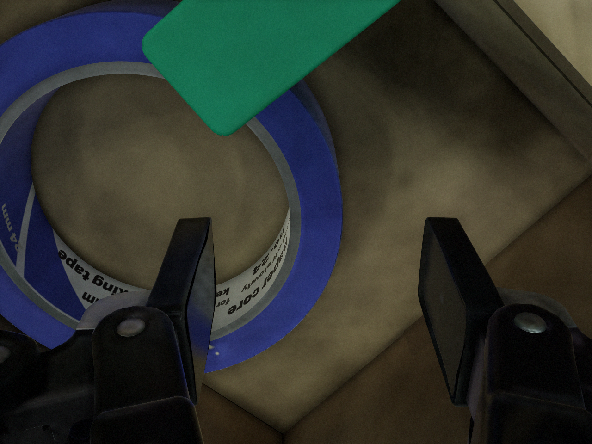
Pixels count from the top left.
how far do the fingers have to go forward to get to the surface at (x=84, y=160)

Approximately 4cm.

Suppose you drive the end effector forward by 3cm. Would you still come up short of the surface at (x=334, y=176)? True or false?

False.

lateral/vertical alignment correction for the surface at (x=84, y=160)

7cm to the left and 1cm up.

left or right of the gripper, the surface at (x=221, y=349)?

Left.

vertical offset of the surface at (x=221, y=349) from the tool axis in the gripper frame?

4cm down.

